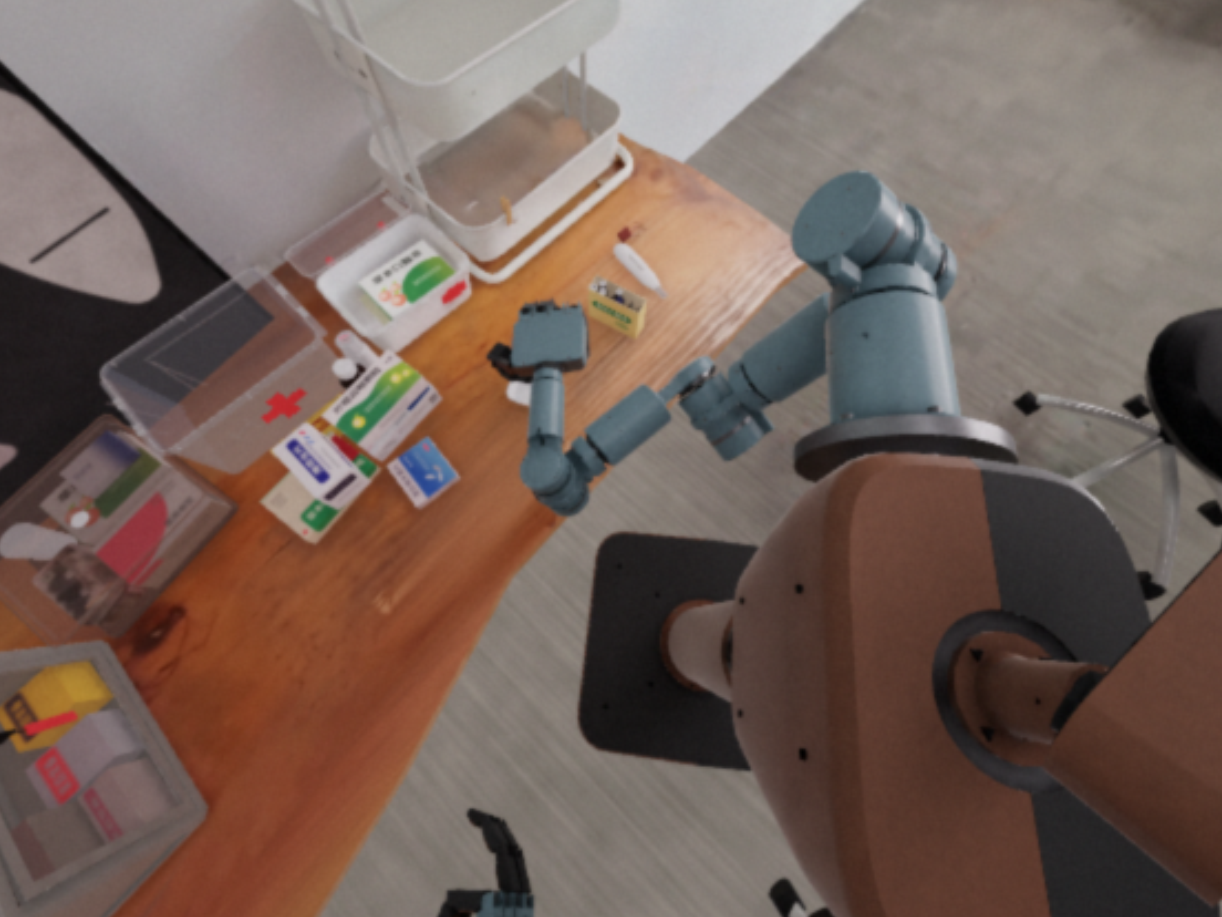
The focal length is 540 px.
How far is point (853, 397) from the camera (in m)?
0.457
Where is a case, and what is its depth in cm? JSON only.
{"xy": [34, 794], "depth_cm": 56.2}
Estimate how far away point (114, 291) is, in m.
0.771
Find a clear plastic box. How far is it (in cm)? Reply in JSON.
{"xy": [251, 337], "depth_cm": 92.6}
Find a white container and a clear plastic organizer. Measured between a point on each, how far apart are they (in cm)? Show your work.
White container: pixel (357, 249), depth: about 92.8 cm
Clear plastic organizer: pixel (138, 590), depth: about 75.8 cm
Difference in the image plane: about 57.8 cm
Depth difference = 92.8 - 75.8 = 17.0 cm
Total distance = sqrt(difference in the image plane^2 + depth difference^2) = sqrt(57.8^2 + 17.0^2) = 60.2 cm
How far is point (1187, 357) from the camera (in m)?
1.318
